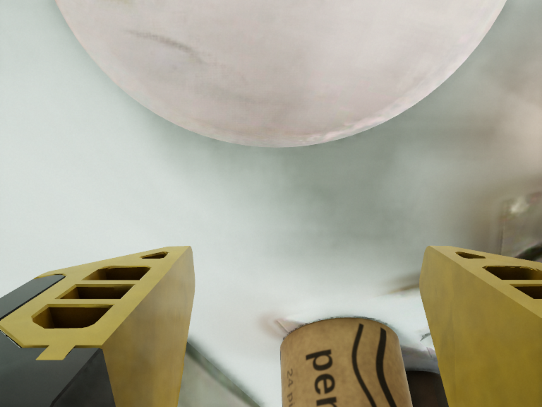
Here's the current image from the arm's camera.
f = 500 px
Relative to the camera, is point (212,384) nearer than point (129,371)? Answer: No.
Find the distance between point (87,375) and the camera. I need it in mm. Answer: 63
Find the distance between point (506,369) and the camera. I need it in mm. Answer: 89
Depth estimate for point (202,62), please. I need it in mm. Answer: 129
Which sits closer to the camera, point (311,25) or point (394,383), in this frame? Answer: point (311,25)
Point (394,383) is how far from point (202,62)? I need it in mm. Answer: 188
